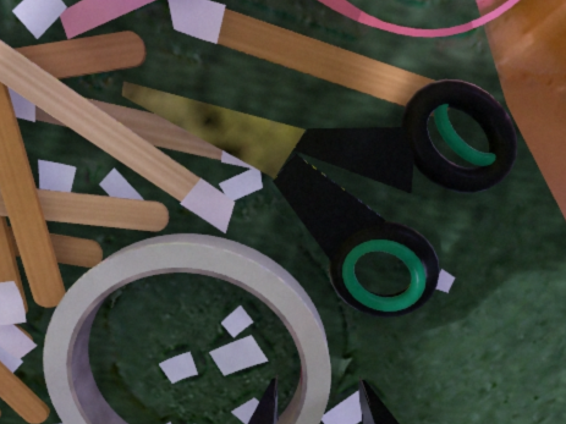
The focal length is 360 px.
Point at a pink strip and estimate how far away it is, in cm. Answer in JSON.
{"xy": [77, 16], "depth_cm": 10.3}
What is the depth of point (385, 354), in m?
0.13
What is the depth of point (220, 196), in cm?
11.6
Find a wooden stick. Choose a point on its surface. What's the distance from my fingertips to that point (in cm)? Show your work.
Where the fingertips would meet: at (317, 382), depth ≈ 12.1 cm
Wooden stick: at (257, 42), depth ≈ 10.6 cm
Forward = object depth - fingertip depth = 10.6 - 12.1 = -1.5 cm
Right of the fingertips ≈ -1.8 cm
Down from the fingertips ≈ -10.6 cm
Total distance = √(forward² + right² + down²) = √((-1.5)² + (-1.8)² + (-10.6)²) = 10.9 cm
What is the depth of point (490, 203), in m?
0.12
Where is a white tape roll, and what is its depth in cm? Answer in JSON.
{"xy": [311, 396], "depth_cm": 12.4}
